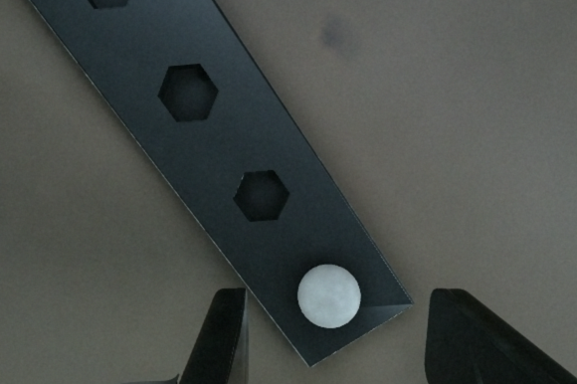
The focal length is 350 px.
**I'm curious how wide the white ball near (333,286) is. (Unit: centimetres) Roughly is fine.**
approx. 2 centimetres

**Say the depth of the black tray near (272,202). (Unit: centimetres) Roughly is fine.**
approx. 12 centimetres

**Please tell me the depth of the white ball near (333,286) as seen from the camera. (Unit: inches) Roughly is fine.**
approx. 4 inches

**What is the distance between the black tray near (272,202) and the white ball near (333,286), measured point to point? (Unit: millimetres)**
approx. 35 millimetres

